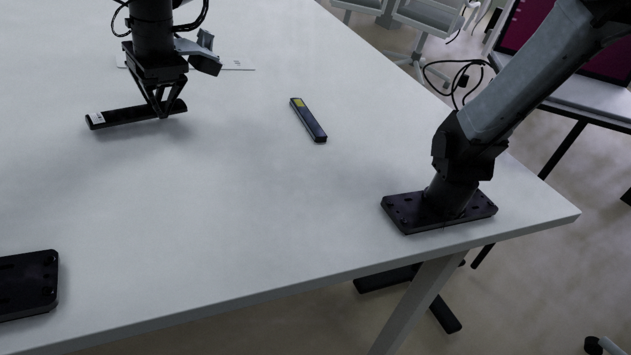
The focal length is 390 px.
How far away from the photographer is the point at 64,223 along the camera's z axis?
45.4 centimetres

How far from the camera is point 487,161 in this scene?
1.869 ft

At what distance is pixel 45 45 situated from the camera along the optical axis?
2.495ft

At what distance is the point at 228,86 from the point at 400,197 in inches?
16.67

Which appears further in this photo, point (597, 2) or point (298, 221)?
point (298, 221)

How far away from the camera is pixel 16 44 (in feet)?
2.425

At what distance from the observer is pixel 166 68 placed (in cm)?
54.7

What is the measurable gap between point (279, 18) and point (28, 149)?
85.6 centimetres

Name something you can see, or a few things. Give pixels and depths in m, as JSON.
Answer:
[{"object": "long dark box", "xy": [319, 133], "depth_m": 0.713}, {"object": "black remote control", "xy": [114, 114], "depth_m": 0.590}]

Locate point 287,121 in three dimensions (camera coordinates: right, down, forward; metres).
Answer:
(-0.054, -0.108, 0.746)

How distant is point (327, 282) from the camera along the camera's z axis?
19.49 inches

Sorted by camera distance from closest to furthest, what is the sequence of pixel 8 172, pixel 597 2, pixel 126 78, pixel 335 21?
pixel 597 2
pixel 8 172
pixel 126 78
pixel 335 21

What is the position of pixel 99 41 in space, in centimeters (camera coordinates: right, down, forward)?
(-46.1, -28.9, 82.3)

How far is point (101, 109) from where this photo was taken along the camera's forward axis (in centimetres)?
64.2

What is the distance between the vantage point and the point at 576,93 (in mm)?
835

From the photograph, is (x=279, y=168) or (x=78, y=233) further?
(x=279, y=168)

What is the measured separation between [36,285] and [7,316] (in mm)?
33

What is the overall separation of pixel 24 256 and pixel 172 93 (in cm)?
30.8
